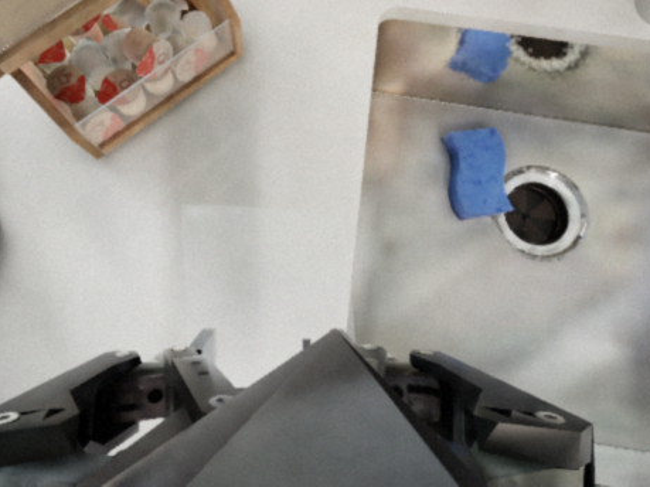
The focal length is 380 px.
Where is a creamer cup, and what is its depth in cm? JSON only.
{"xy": [153, 57], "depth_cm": 30.1}
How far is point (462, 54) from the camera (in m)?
0.430
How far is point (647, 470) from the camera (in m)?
0.378
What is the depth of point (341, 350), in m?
0.054
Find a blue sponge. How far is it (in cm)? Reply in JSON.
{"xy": [472, 191], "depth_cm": 49.3}
